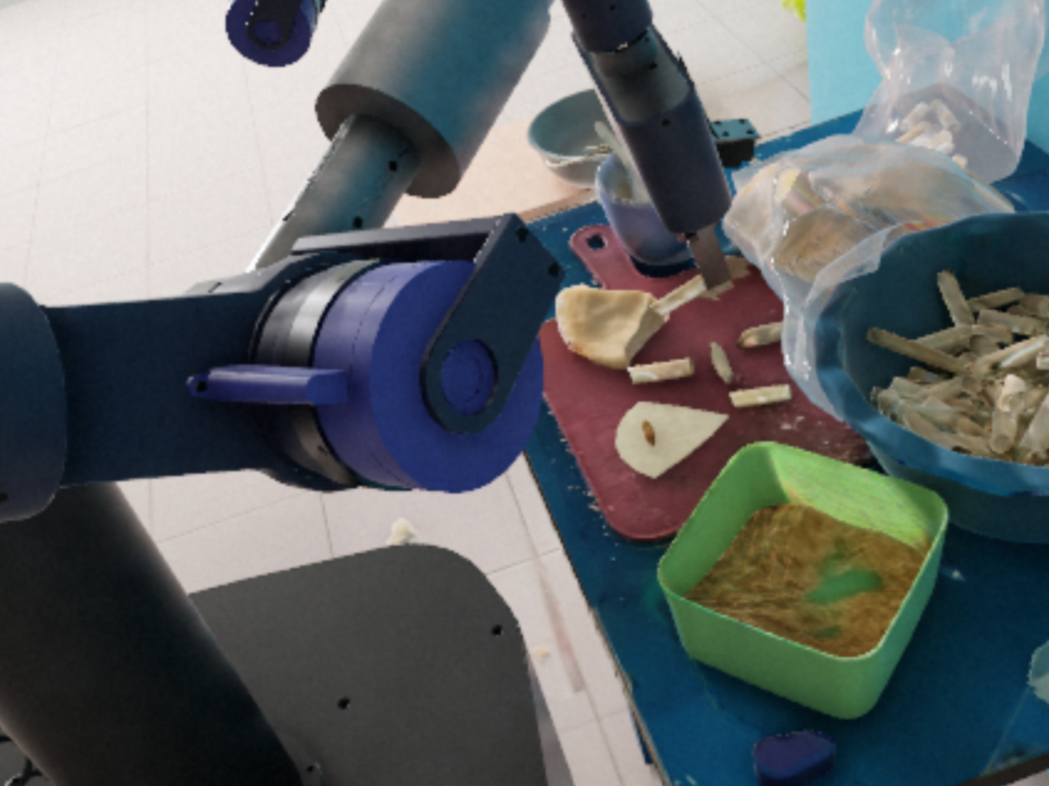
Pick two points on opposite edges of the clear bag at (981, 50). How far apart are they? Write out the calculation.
Actual size ≈ 13.9 cm
Edge pixels: (868, 10), (1045, 73)
Size in pixels = √((1045 - 868)² + (73 - 10)²) = 188 px
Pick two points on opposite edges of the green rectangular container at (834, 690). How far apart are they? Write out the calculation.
Actual size ≈ 13.0 cm
Edge pixels: (687, 522), (919, 619)
Size in pixels = √((919 - 687)² + (619 - 522)²) = 251 px
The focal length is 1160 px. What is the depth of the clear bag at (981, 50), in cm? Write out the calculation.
Distance = focal length · actual size / size in pixels = 1160 · 13.9 / 188 = 85.8 cm
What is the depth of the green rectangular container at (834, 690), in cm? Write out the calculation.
Distance = focal length · actual size / size in pixels = 1160 · 13.0 / 251 = 60.1 cm
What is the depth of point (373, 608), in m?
1.189
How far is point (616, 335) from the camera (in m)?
0.843
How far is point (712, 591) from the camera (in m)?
0.654
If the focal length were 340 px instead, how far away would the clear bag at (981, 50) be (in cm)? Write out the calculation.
Distance = focal length · actual size / size in pixels = 340 · 13.9 / 188 = 25.1 cm
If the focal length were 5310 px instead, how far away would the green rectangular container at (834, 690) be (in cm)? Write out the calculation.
Distance = focal length · actual size / size in pixels = 5310 · 13.0 / 251 = 275.0 cm
